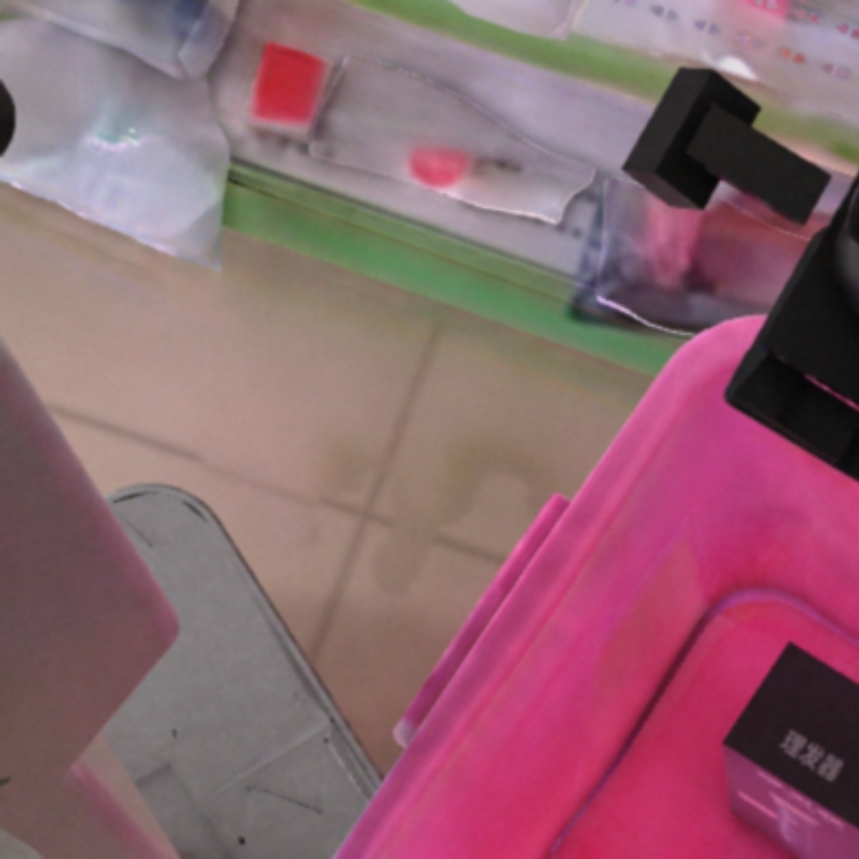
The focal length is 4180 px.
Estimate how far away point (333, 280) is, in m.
2.760
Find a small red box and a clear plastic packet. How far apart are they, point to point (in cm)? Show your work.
Small red box: pixel (271, 99), depth: about 259.3 cm
Clear plastic packet: pixel (415, 125), depth: about 259.5 cm
Difference across the image: about 9.0 cm
Depth difference = 259.5 - 259.3 = 0.2 cm
Total distance = sqrt(difference across the image^2 + depth difference^2) = sqrt(9.0^2 + 0.2^2) = 9.0 cm
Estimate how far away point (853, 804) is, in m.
2.040
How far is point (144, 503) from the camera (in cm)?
245.9
